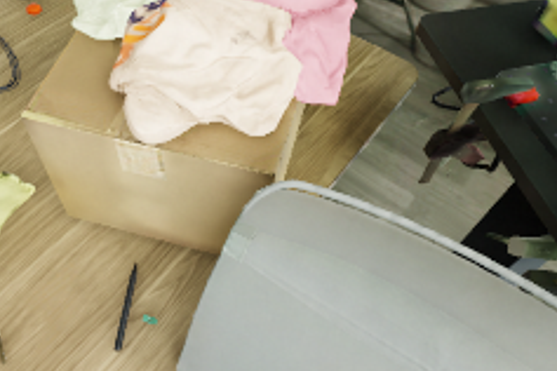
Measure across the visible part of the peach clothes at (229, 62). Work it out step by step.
Real span ≈ 23.9 cm
Edge pixels: (113, 70), (295, 58)
Span in pixels = sqrt((295 - 113)^2 + (70 - 58)^2) = 182 px
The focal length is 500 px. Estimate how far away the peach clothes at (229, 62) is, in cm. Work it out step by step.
Distance from the camera = focal length * real span / span in pixels = 500 * 23.9 / 182 = 65.7 cm
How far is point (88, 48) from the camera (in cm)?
71.9
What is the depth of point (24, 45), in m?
1.108
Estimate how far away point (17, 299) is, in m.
0.770
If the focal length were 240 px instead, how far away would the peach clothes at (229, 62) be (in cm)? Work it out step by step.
Distance from the camera = focal length * real span / span in pixels = 240 * 23.9 / 182 = 31.5 cm
